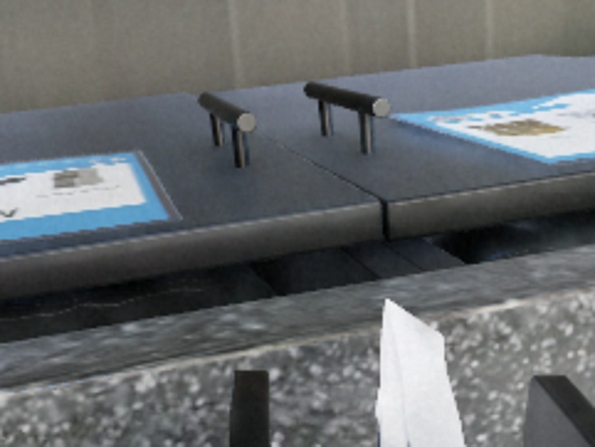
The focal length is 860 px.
Seen from the camera, pixel (45, 361) lies at a depth of 0.205 meters.
The distance between the camera and pixel (134, 87) comes out to 1.023 meters.
As for pixel (146, 228) and pixel (213, 369), the farther away is pixel (146, 228).
The depth of pixel (354, 423) is 0.213 meters.
Comparing how far pixel (574, 203) and pixel (40, 11) are from the camera, the nearer is pixel (574, 203).
The estimated distance from pixel (45, 361) to pixel (40, 11) is 0.851 meters.
